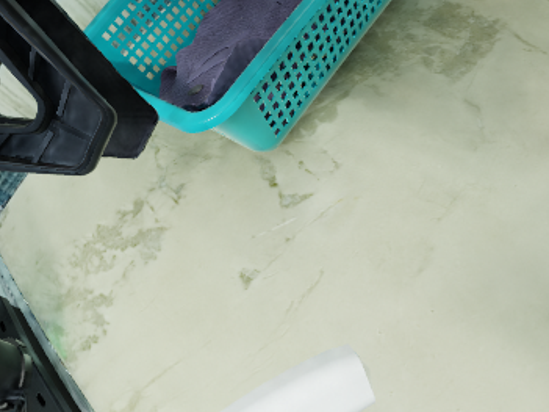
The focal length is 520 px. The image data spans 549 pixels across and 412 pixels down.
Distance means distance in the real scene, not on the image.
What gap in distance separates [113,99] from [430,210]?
262mm

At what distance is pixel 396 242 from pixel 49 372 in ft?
1.107

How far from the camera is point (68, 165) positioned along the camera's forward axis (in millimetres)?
98

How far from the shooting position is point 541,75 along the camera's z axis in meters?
0.361

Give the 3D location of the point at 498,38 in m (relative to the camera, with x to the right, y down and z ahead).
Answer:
(0.188, -0.142, 0.394)

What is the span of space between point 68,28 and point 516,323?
29.1 cm

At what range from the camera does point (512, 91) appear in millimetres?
367

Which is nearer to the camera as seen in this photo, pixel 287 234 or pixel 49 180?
pixel 287 234

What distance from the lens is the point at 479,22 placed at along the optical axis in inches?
16.13

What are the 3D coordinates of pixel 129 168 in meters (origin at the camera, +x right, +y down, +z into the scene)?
(-0.150, -0.040, 0.521)

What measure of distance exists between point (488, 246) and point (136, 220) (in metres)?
0.316

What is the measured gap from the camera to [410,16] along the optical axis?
0.447 meters

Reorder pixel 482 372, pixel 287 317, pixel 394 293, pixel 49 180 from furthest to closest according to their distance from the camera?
pixel 49 180, pixel 287 317, pixel 394 293, pixel 482 372

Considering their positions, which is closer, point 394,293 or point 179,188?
point 394,293

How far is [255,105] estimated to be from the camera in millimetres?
378

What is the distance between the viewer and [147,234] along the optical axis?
466mm

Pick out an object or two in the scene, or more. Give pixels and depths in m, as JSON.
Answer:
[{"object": "teal plastic basket", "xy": [241, 121], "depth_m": 0.377}]

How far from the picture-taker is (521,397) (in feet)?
0.894
